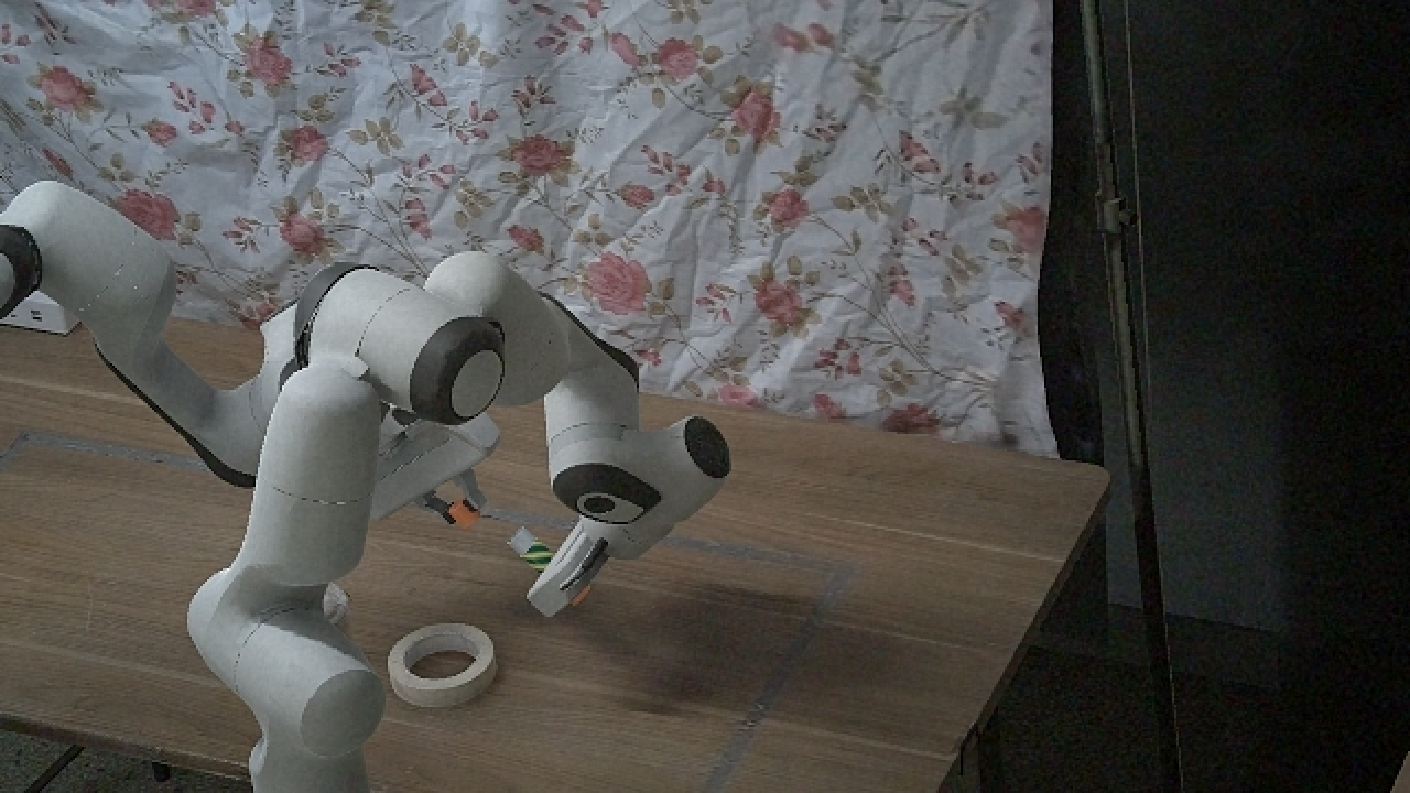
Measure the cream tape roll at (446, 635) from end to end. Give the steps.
Physical size ≈ 11.6 cm
Opposite edges: (387, 665), (495, 665)
Size in the image = 495 - 387 = 108 px
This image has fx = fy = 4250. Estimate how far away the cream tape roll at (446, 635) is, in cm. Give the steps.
Depth = focal length × physical size / size in the image = 4250 × 11.6 / 108 = 456.5 cm
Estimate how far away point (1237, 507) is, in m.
5.583
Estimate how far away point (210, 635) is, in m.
4.042
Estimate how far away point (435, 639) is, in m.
4.567
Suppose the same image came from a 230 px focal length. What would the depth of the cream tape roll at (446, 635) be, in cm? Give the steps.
Depth = focal length × physical size / size in the image = 230 × 11.6 / 108 = 24.7 cm
